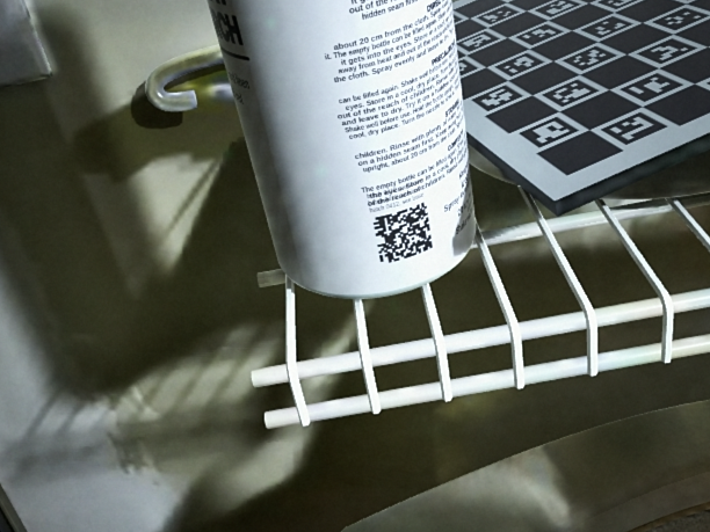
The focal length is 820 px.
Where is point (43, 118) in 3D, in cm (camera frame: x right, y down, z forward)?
(-21.4, -10.1, 56.0)

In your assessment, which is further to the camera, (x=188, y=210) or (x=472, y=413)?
(x=472, y=413)

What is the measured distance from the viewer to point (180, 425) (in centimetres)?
71.9

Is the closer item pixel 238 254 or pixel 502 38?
pixel 502 38

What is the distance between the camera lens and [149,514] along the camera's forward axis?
776 mm

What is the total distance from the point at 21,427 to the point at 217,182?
11.75 inches

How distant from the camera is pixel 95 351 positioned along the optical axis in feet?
2.195

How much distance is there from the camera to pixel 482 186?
0.612m

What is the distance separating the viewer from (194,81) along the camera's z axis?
0.553 m

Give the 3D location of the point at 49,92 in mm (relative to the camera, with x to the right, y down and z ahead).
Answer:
(-206, -117, 550)

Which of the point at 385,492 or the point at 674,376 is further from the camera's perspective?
the point at 385,492

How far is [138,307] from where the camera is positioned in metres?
0.649

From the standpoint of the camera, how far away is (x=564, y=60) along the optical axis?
0.330 metres

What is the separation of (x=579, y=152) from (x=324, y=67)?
8.9 centimetres

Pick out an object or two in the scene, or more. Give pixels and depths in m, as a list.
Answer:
- white spray bottle (377,150): 0.266 m

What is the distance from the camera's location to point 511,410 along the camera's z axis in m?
0.735

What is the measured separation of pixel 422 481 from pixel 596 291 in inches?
9.80

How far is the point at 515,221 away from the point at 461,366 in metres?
0.144
